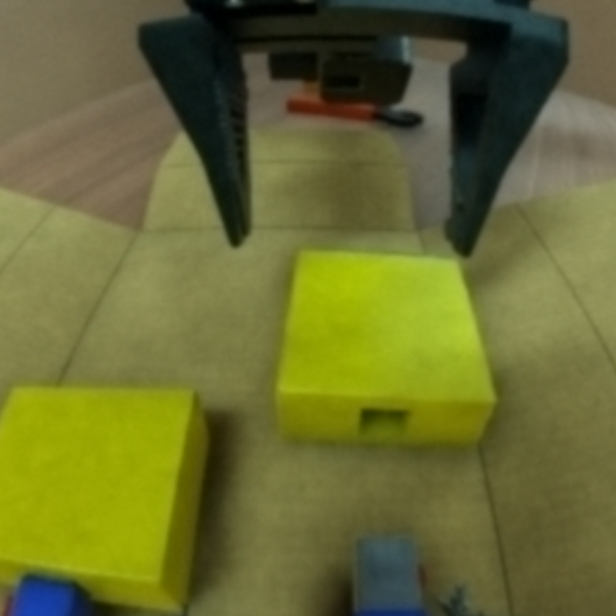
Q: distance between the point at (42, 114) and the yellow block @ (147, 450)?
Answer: ~0.547 m
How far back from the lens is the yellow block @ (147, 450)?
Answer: ~0.110 m
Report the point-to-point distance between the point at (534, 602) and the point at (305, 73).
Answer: ~0.225 m
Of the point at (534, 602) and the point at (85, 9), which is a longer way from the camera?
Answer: the point at (85, 9)
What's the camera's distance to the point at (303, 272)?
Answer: ~0.169 m
